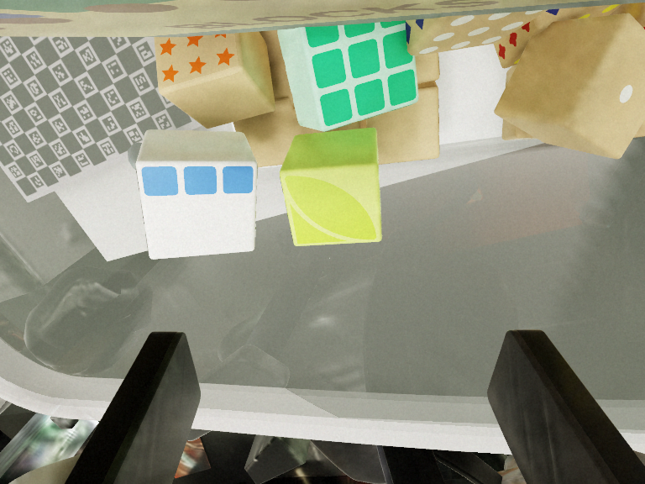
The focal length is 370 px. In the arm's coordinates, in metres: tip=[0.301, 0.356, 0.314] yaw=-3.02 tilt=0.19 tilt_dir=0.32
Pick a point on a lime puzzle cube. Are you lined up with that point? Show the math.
Lime puzzle cube: at (335, 165)
Going straight down, the gripper lands at: (384, 116)
Offset right in the picture ~ -0.022 m
Offset up in the picture ~ -0.004 m
Picture right, in the arm's axes = (cos(yaw), sin(yaw)) = (cos(-3.02), sin(-3.02)) = (-0.993, -0.121)
Picture up, in the arm's axes = (-sin(yaw), cos(yaw)) = (0.121, -0.993)
Move = offset right * picture right + offset up * picture up = -0.022 * (-0.993, -0.121) + (-0.004) * (0.121, -0.993) = (0.021, 0.007) m
New position = tip + move = (0.301, 0.356) + (0.021, 0.007) = (0.322, 0.363) m
Length of the move = sqrt(0.021**2 + 0.007**2) = 0.022 m
Lined up (within 0.02 m)? 0.022 >= 0.02, so no
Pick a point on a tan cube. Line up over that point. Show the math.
Tan cube: at (601, 83)
Going straight down, the gripper lands at: (384, 116)
Offset right in the picture ~ 0.105 m
Offset up in the picture ~ 0.038 m
Picture right, in the arm's axes = (cos(yaw), sin(yaw)) = (cos(-3.02), sin(-3.02)) = (-0.993, -0.121)
Picture up, in the arm's axes = (-sin(yaw), cos(yaw)) = (0.121, -0.993)
Move = offset right * picture right + offset up * picture up = 0.105 * (-0.993, -0.121) + 0.038 * (0.121, -0.993) = (-0.100, -0.050) m
New position = tip + move = (0.301, 0.356) + (-0.100, -0.050) = (0.201, 0.306) m
Length of the move = sqrt((-0.100)**2 + (-0.050)**2) = 0.112 m
Lined up before the move (within 0.02 m)? 0.112 >= 0.02, so no
